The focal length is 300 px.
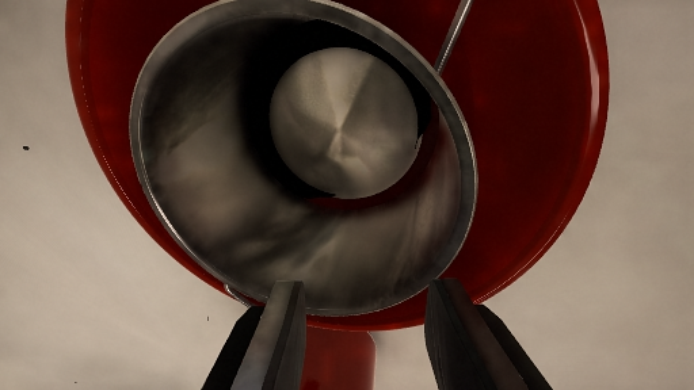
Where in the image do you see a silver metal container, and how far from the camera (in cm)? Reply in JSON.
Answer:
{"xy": [403, 233], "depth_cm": 11.8}

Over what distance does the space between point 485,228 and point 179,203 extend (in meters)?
0.112

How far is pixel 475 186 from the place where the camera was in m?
0.071

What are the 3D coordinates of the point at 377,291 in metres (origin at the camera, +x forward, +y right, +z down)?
(0.101, 0.010, 0.033)

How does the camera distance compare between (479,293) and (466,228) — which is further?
(479,293)

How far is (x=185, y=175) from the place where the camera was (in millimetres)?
103

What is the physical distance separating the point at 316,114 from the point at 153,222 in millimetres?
83

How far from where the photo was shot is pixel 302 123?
0.140 meters

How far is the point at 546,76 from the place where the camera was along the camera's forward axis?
0.080 m

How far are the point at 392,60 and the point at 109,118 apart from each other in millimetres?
106

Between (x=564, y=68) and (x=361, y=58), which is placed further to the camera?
(x=361, y=58)

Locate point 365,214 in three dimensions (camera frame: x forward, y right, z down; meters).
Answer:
(0.151, 0.009, 0.010)

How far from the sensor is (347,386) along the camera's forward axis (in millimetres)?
178

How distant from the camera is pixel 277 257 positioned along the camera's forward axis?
0.122 metres

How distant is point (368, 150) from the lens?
141 mm

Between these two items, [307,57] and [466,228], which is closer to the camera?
[466,228]

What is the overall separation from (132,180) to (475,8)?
0.443 ft

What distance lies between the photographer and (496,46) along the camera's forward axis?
0.302ft
